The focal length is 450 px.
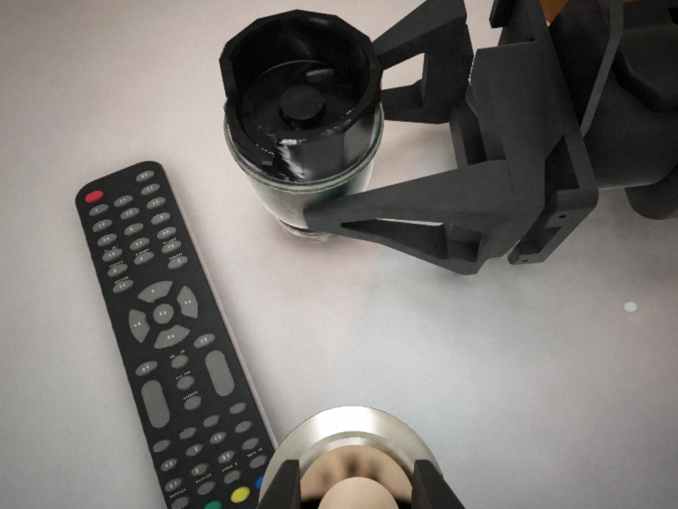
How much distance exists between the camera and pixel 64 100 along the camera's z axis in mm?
276

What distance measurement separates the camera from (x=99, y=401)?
212 mm

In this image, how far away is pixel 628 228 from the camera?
24.1 centimetres

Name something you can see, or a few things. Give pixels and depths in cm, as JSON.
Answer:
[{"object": "glass container", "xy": [318, 143], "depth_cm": 14.6}, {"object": "black remote control", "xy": [189, 353], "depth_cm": 20.2}]

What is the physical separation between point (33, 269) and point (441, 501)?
240 mm

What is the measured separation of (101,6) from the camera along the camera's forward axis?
0.299 m

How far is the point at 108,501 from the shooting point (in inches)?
7.76

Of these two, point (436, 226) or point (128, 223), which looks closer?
point (436, 226)

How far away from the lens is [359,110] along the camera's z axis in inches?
5.78

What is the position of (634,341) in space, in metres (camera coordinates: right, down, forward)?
(0.143, 0.042, 0.219)

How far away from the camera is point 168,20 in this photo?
0.298 meters

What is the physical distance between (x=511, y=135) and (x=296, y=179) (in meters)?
0.077

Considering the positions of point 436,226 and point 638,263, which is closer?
point 436,226

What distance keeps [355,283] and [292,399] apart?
0.064 m

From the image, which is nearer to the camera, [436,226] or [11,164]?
[436,226]

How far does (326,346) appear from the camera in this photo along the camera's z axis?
0.722 feet

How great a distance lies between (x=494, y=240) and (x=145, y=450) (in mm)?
176

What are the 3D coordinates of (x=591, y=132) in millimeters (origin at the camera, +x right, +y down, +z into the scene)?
(93, -45, 167)
